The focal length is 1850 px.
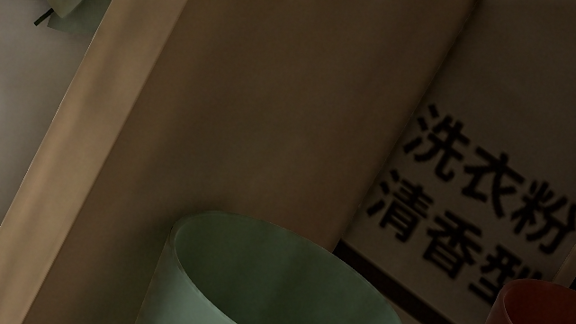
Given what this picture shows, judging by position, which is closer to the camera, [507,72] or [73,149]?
[73,149]

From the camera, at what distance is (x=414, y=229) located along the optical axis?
63.0cm

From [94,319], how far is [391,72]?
13.8cm

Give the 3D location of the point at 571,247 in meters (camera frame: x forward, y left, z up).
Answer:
(0.605, -0.093, -0.028)

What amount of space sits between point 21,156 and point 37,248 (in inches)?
2.61

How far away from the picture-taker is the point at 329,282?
522mm

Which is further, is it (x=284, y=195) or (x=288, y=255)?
(x=284, y=195)

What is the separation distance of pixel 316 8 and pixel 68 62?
6.9 centimetres

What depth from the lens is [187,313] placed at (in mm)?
467

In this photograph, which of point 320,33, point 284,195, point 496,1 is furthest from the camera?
point 496,1

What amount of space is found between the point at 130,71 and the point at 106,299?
3.38 inches

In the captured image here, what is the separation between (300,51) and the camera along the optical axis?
0.503 meters

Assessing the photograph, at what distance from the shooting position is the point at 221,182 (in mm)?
514

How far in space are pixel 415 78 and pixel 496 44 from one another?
0.095 feet

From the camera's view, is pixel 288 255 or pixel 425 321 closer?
pixel 288 255

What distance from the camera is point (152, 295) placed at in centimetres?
48.3

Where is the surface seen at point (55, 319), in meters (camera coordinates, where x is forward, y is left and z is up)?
(0.474, 0.060, -0.040)

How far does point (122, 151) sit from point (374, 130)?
173 millimetres

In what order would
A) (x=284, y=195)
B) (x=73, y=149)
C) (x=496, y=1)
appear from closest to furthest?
(x=73, y=149)
(x=284, y=195)
(x=496, y=1)

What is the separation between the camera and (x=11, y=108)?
506mm

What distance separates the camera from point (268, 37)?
1.568 ft

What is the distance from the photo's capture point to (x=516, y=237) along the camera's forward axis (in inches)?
24.16

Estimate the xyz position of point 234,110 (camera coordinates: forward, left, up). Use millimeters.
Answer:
(489, 14, 14)
